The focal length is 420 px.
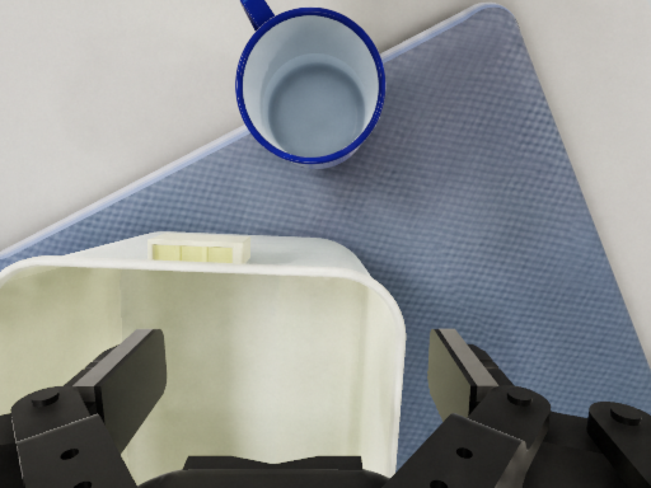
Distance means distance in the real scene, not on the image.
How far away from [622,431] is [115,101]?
34.1cm

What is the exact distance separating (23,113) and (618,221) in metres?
0.458

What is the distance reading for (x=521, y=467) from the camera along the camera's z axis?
70 mm

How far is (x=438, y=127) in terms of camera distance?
0.289 m

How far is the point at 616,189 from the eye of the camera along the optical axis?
31.8 cm

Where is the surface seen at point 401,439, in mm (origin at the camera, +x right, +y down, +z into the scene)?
(60, 155, 330)

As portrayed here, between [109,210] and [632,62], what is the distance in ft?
1.293

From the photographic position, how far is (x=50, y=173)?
1.034 feet

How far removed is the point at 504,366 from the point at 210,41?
327 millimetres

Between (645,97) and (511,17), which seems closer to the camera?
(511,17)

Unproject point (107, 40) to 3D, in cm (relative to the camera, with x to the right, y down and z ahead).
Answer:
(-15.7, -14.7, 29.9)

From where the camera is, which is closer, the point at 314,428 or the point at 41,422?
the point at 41,422

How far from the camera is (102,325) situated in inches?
11.33

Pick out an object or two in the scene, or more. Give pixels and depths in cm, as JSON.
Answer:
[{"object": "blue cup", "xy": [296, 97], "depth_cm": 28.3}]

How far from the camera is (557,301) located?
1.020 feet

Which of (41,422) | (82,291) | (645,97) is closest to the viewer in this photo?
(41,422)

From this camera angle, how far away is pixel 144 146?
1.024ft

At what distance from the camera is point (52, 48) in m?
0.300
